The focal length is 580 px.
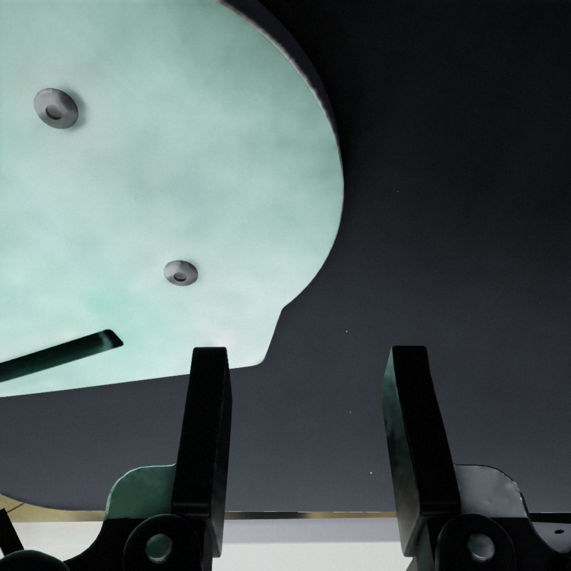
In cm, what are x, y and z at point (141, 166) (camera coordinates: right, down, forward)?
(-4.5, -3.7, 18.1)

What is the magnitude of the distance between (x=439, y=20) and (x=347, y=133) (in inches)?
1.74

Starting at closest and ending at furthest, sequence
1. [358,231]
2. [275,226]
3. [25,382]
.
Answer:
[275,226], [358,231], [25,382]

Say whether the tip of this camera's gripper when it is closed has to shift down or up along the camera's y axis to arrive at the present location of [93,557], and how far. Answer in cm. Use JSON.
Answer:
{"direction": "down", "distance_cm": 2.5}

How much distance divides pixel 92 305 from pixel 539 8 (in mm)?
182

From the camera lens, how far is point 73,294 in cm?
22.0

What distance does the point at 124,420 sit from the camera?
31.5cm

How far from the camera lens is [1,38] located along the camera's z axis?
0.155 metres

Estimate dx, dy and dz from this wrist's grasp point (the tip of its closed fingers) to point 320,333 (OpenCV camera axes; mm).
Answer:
(11, 3, 133)

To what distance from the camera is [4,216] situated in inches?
7.68

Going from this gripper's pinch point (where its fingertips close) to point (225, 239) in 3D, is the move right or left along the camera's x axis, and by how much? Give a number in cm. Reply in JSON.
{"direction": "left", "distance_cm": 2.6}

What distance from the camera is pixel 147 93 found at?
165mm

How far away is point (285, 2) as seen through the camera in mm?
168

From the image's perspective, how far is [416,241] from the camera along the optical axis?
8.99 inches

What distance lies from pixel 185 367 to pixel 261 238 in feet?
0.261

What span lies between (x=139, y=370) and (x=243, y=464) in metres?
0.123

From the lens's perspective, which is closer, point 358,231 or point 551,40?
point 551,40

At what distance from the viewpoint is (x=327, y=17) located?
170 mm

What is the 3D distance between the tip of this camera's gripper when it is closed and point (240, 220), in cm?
7.8

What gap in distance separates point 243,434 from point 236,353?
9.7 centimetres

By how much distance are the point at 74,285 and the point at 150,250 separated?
36mm

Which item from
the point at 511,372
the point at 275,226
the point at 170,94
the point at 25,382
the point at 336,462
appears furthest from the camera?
the point at 336,462

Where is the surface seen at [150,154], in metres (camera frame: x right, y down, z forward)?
(-0.042, -0.041, 0.178)

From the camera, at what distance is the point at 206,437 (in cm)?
10.7

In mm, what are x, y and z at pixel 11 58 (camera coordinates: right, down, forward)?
(-75, -62, 158)

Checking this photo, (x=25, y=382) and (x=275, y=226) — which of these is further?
(x=25, y=382)

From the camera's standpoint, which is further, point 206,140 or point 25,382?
point 25,382
